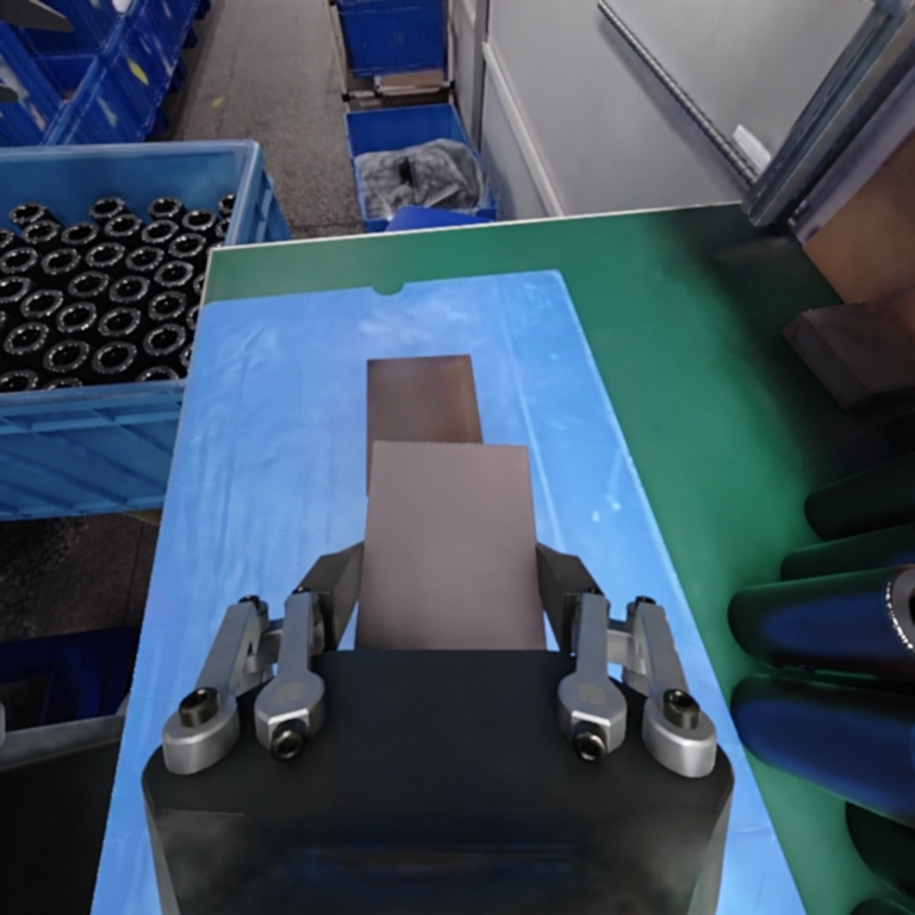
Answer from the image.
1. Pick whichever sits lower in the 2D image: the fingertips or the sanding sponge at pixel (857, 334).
the fingertips
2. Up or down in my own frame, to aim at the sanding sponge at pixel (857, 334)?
up
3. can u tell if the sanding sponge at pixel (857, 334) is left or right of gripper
right
